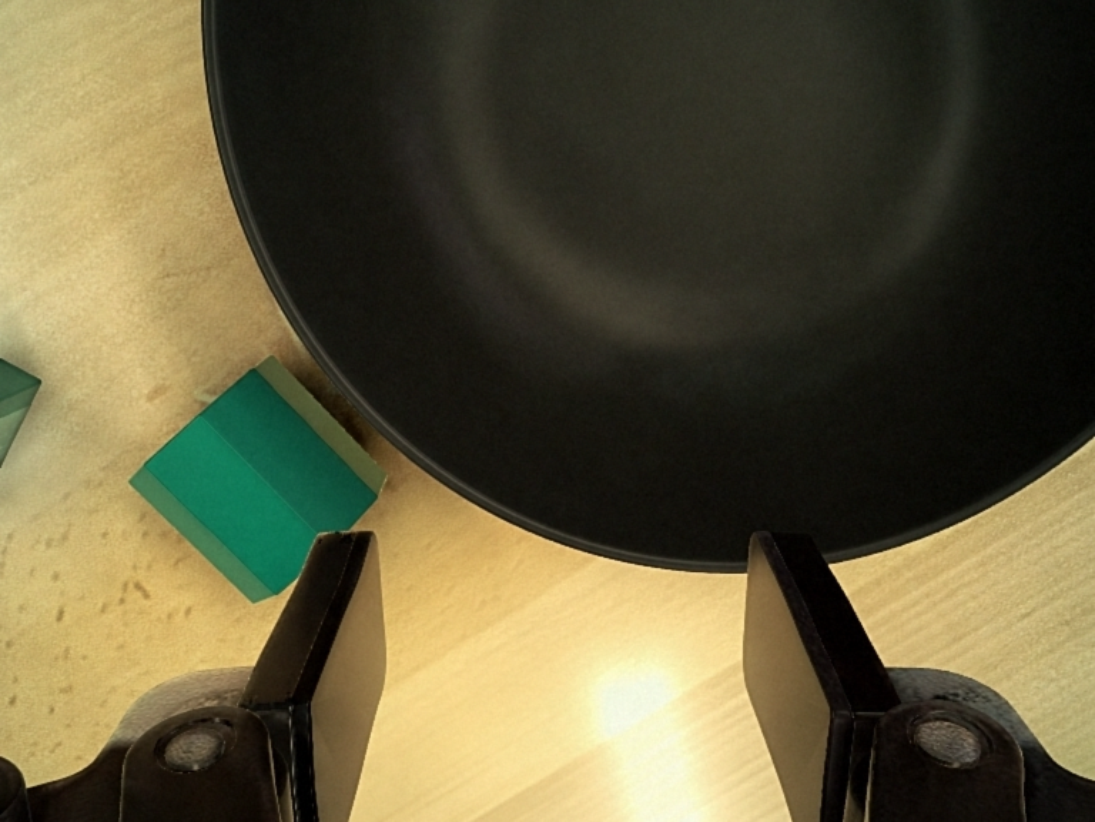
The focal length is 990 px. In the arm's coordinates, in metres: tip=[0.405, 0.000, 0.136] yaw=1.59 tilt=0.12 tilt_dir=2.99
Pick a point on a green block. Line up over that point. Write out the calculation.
Green block: pixel (304, 485)
Going straight down, the gripper lands at: (549, 459)
Error right in the picture ≈ -0.050 m
Error up in the picture ≈ -0.008 m
Picture right, in the arm's axes = (cos(yaw), sin(yaw)) = (cos(1.59), sin(1.59)) = (-0.019, 1.000)
Picture up, in the arm's axes = (-sin(yaw), cos(yaw)) = (-1.000, -0.019)
Move = error right · picture right + error up · picture up = -0.050 · (-0.019, 1.000) + (-0.008) · (-1.000, -0.019) = (0.009, -0.050) m
New position = tip + move = (0.405, 0.000) + (0.009, -0.050) = (0.414, -0.050) m
Length of the move = √(0.009² + (-0.050)²) = 0.051 m
Lined up already (within 0.02 m)? 0.051 ≥ 0.02, so no
